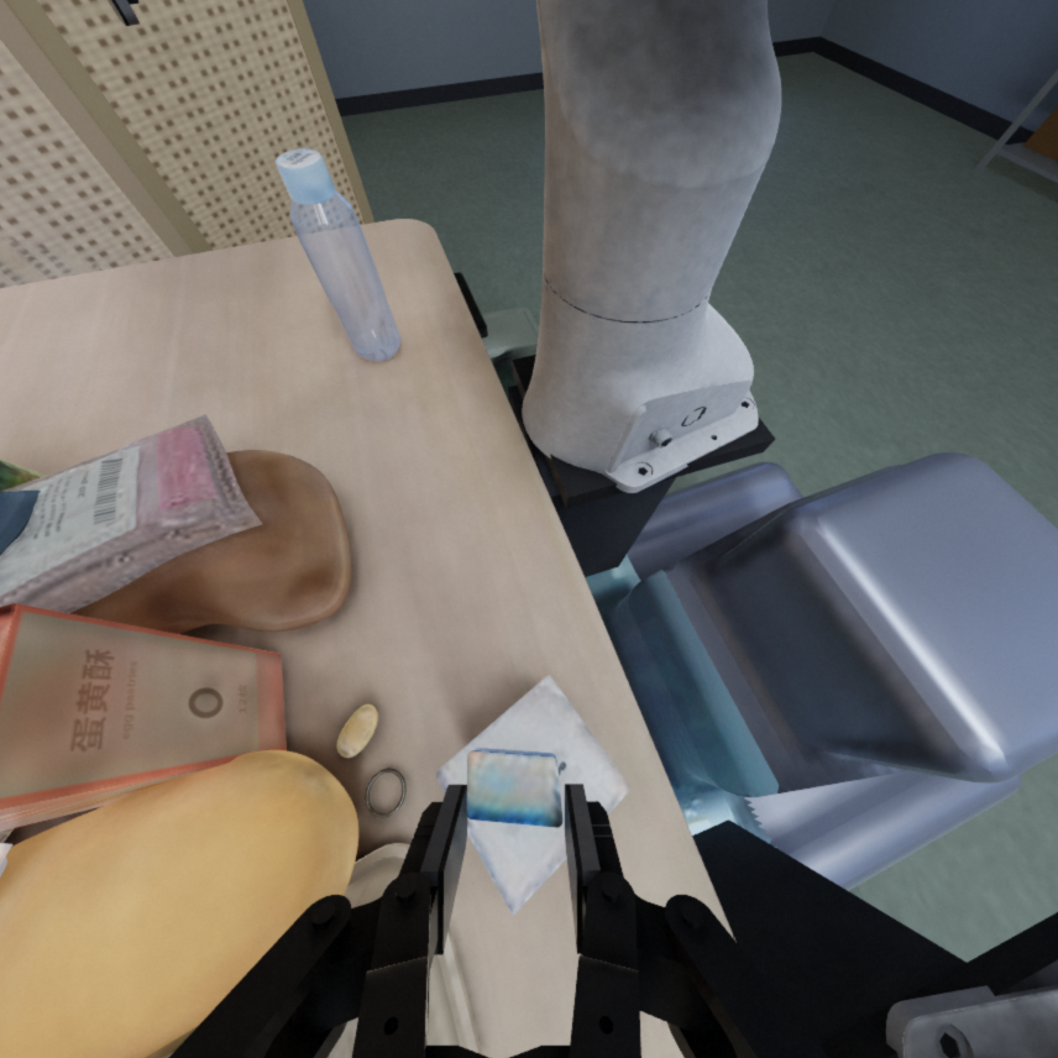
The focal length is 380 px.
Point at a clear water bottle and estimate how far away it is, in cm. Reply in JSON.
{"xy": [377, 340], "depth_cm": 39.2}
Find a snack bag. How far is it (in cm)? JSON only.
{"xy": [88, 522], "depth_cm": 22.2}
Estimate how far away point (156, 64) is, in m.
0.62
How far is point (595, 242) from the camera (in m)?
0.19
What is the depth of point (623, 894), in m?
0.10
